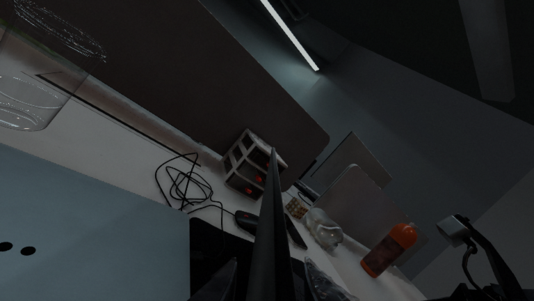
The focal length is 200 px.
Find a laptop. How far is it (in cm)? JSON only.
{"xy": [275, 255], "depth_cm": 6.0}
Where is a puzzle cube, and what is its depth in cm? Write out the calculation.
Position in the image: (297, 211)
Endpoints: (289, 201), (303, 215)
Apparent size = sqrt((303 - 289)**2 + (215 - 201)**2) = 20 px
Physical size ~ 8.0 cm
Distance = focal length * physical size / apparent size = 200 * 8.0 / 20 = 80.0 cm
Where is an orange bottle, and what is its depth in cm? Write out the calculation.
Position in the image: (379, 258)
Endpoints: (366, 273), (414, 225)
Apparent size = sqrt((414 - 366)**2 + (273 - 225)**2) = 68 px
Physical size ~ 29.9 cm
Distance = focal length * physical size / apparent size = 200 * 29.9 / 68 = 87.9 cm
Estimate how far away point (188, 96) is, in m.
0.606
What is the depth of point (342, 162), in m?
1.378
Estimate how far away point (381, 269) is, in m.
0.869
